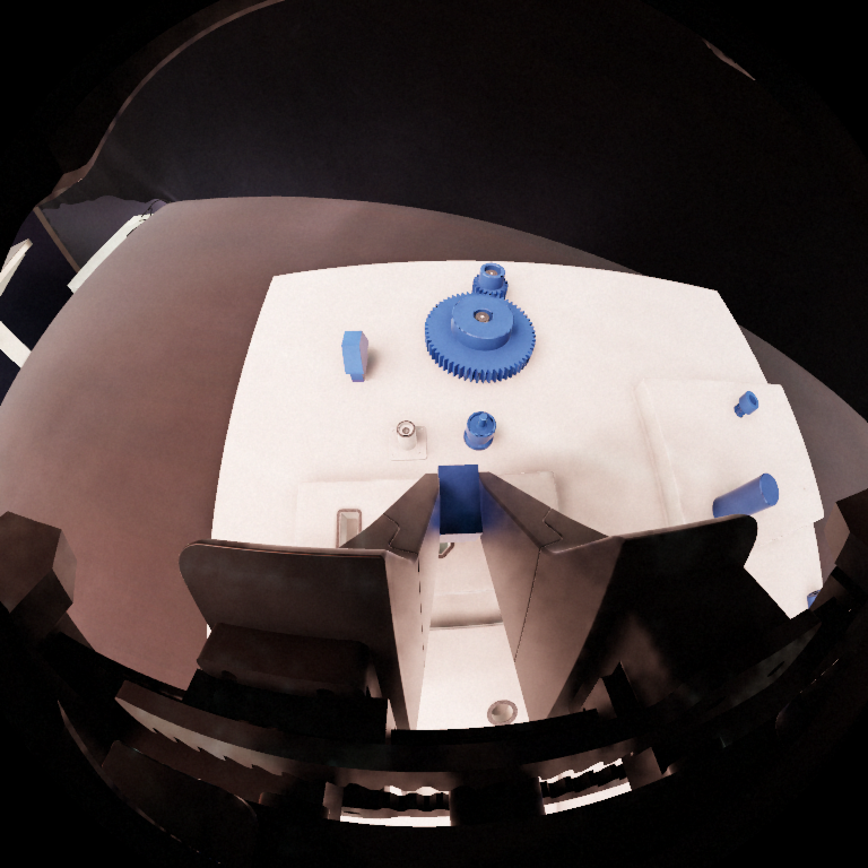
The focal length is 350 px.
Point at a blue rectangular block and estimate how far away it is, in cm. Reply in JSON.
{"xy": [454, 518], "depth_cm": 9.8}
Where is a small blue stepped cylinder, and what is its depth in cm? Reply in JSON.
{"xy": [485, 425], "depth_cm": 15.9}
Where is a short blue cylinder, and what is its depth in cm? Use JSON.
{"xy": [761, 496], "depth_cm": 10.7}
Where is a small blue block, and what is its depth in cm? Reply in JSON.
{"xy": [358, 347], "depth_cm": 16.5}
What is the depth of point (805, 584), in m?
0.126
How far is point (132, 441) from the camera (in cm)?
17.7
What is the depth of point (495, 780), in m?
0.024
